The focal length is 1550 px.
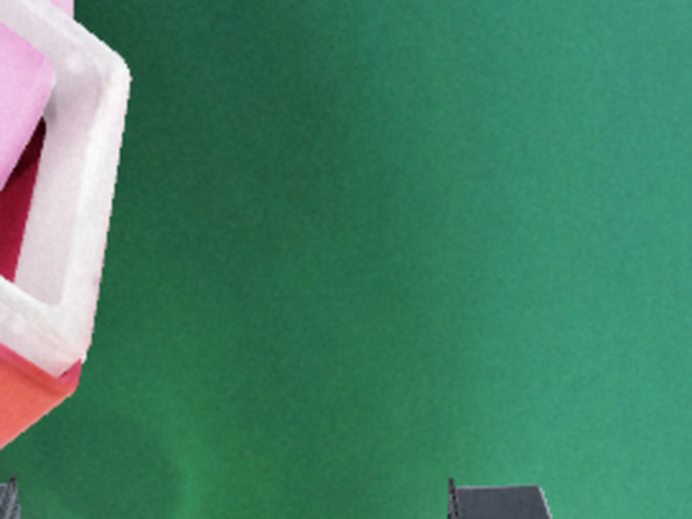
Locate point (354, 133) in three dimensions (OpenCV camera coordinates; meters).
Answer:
(0.002, -0.029, 0.357)

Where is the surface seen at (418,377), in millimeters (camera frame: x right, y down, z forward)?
(17, 27, 356)

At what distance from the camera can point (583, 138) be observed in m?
0.41

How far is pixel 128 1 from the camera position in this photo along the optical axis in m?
0.32

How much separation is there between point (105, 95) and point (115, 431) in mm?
76

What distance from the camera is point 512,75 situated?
39.6 centimetres

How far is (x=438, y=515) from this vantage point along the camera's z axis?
351 mm

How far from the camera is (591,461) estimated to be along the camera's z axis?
1.272ft

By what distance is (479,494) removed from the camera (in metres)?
0.14

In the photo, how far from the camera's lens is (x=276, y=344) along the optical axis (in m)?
0.33

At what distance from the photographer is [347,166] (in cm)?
35.4

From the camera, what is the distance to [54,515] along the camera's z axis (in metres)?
0.29

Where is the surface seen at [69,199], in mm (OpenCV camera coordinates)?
(-42, -9, 236)

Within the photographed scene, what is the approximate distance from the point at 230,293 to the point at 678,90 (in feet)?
0.56
